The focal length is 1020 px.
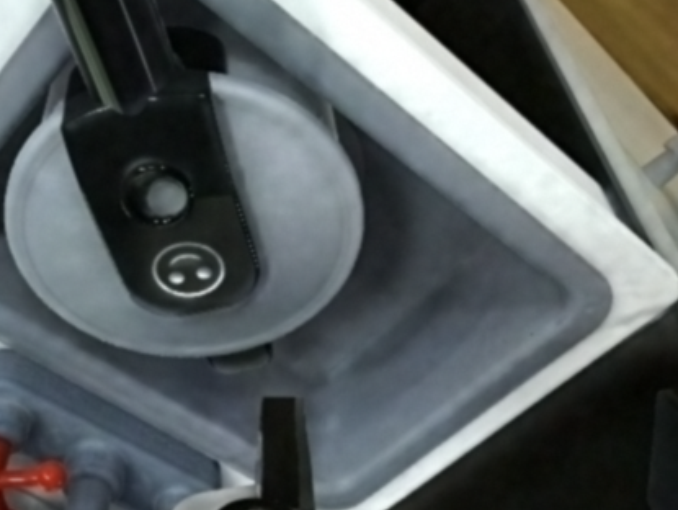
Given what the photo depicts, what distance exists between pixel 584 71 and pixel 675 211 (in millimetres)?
129

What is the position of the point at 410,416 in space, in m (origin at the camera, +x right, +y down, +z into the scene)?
(0.034, 0.075, 0.475)

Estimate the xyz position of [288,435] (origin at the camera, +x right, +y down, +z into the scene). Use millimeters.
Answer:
(-7, 26, 146)

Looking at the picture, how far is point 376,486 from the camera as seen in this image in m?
0.49

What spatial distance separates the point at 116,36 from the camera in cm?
30.8

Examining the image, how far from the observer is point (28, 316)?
1.369ft

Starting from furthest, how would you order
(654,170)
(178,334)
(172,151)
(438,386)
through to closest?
(654,170) → (438,386) → (178,334) → (172,151)

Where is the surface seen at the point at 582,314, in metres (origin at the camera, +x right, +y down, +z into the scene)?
(0.102, 0.025, 0.432)

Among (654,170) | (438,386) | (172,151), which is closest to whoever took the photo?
(172,151)

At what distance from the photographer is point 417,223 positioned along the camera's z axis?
48.7 cm

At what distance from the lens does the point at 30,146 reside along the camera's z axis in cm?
34.3

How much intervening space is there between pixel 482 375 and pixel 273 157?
15.9 centimetres

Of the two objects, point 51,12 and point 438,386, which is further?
point 438,386

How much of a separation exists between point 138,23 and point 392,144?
0.11 m

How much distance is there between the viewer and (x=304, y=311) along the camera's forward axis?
40.3cm

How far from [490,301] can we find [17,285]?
211mm

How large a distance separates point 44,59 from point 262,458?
24.5 centimetres

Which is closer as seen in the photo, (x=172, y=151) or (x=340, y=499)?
(x=172, y=151)

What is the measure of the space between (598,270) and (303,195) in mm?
136

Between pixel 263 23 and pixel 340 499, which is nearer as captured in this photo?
pixel 263 23

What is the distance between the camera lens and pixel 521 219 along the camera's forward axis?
40.1 cm

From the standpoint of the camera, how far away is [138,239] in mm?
351

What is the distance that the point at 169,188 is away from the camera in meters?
0.34
